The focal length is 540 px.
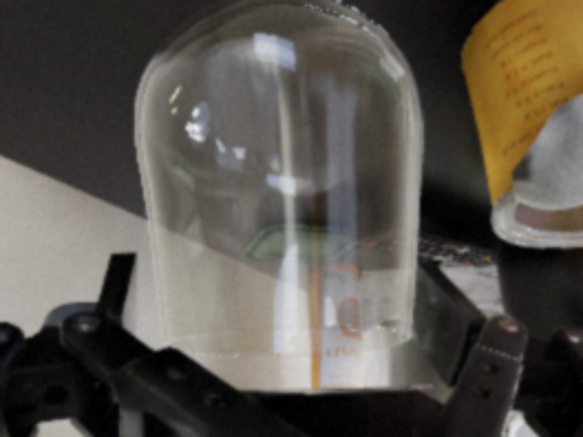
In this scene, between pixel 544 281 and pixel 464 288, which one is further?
pixel 464 288

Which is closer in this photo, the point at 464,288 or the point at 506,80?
the point at 506,80

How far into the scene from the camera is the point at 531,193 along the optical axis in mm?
135

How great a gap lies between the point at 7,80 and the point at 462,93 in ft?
0.631

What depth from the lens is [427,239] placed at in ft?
1.152

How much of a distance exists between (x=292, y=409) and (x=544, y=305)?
0.249 metres

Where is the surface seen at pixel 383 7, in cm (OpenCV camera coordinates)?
(3.3, -7.2, 17.6)

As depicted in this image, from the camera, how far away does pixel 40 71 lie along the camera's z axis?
7.53 inches

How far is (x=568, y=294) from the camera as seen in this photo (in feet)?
0.924

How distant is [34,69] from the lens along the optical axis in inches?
7.45

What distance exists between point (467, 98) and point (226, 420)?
0.198 meters

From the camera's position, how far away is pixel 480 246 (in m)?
0.382

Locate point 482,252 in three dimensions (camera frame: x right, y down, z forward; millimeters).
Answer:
(143, 23, 389)

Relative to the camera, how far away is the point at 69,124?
232 mm

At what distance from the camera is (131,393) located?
0.087m

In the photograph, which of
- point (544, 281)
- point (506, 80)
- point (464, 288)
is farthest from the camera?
point (464, 288)

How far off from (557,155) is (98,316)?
0.381 ft
